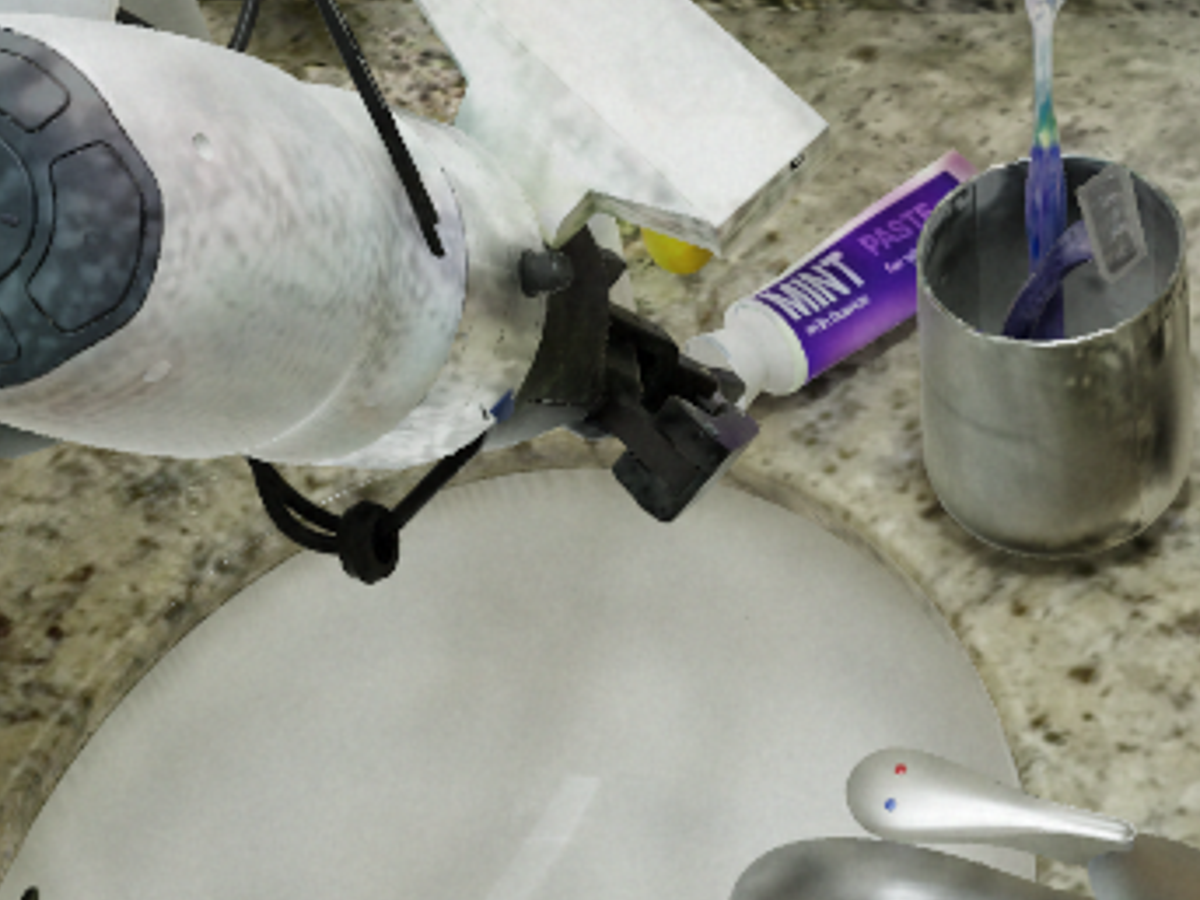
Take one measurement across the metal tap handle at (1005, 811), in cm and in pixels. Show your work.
Real span ~ 7.2 cm
Opposite edges: (847, 785), (1132, 833)
Span in pixels = sqrt((1132 - 847)**2 + (833 - 785)**2) = 289 px
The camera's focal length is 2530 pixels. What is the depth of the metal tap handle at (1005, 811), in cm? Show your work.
Distance from the camera = focal length * real span / span in pixels = 2530 * 7.2 / 289 = 63.0 cm
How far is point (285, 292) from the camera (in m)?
0.509
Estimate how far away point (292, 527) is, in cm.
67.3
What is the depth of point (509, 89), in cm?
61.8
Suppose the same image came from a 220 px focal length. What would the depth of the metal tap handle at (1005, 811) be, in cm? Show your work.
Distance from the camera = focal length * real span / span in pixels = 220 * 7.2 / 289 = 5.5 cm
